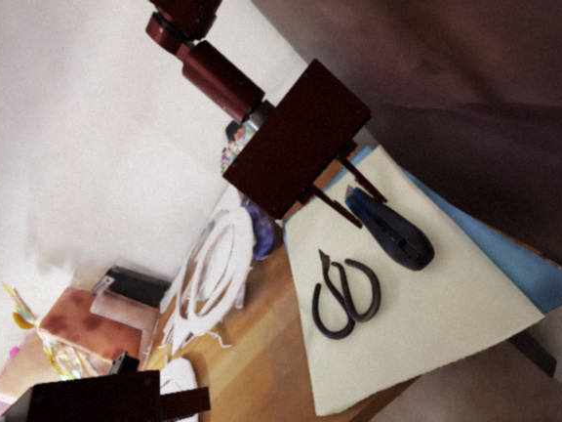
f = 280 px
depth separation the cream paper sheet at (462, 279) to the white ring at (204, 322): 260 millimeters
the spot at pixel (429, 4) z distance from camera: 269 millimeters
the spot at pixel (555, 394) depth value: 700 millimeters
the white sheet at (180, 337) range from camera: 597 millimeters
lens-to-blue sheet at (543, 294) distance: 218 millimeters
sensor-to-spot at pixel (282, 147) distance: 314 millimeters
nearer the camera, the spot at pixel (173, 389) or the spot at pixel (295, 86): The spot at pixel (295, 86)
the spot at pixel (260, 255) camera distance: 510 millimeters
